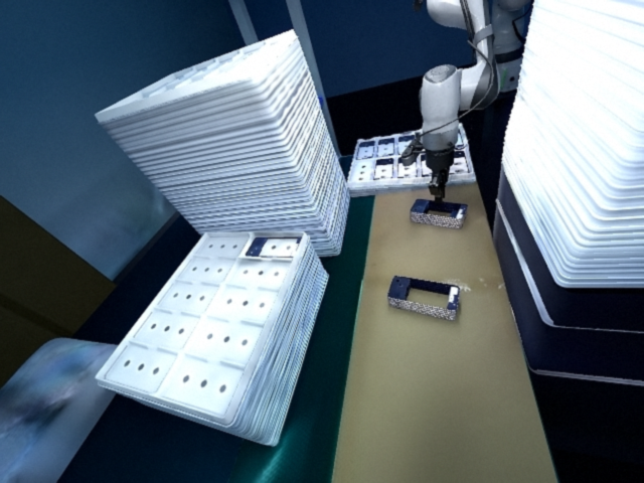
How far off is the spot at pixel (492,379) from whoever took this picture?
54.9 cm
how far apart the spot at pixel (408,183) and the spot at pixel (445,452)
82.7 cm
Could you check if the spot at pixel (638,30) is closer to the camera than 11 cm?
no
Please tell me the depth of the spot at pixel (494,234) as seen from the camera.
78.2 cm
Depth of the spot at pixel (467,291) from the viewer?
70.0 cm
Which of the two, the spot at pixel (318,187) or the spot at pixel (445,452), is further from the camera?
the spot at pixel (318,187)
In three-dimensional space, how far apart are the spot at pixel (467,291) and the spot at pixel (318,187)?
50.2 cm
